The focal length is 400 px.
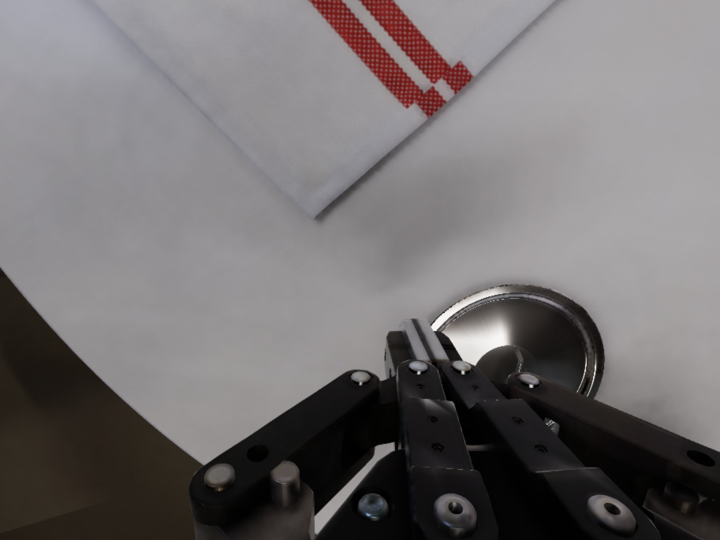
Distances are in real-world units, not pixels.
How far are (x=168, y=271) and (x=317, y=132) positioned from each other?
0.098 meters

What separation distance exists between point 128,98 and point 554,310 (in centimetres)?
22.1

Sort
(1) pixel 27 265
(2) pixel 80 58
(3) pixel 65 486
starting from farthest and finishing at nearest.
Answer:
1. (3) pixel 65 486
2. (1) pixel 27 265
3. (2) pixel 80 58

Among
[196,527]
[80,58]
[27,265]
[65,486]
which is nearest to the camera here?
[196,527]

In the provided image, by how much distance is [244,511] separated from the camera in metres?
0.076

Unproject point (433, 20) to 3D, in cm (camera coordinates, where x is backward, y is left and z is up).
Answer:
(-16.4, -2.9, 10.0)

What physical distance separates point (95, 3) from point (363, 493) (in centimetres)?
19.8

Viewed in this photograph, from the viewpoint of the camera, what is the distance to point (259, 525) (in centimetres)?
7.5

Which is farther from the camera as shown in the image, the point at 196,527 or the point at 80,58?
the point at 80,58

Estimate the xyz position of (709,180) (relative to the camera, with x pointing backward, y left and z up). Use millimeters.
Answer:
(-189, -158, 41)

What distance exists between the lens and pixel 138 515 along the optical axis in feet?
3.810

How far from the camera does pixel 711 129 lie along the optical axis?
183 millimetres

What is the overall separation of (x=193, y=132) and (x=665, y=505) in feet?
0.649

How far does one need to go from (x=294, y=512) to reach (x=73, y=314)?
180mm

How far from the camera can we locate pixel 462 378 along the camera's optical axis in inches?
4.68

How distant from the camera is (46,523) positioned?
1.161 m

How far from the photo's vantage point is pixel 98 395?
103.8cm

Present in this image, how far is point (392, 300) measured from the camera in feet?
0.659

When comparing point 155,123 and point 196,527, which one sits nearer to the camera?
point 196,527

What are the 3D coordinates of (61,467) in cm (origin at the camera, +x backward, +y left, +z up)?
(-110.3, 85.3, -56.6)

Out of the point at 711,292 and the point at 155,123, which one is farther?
the point at 711,292

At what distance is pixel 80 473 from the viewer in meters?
1.110
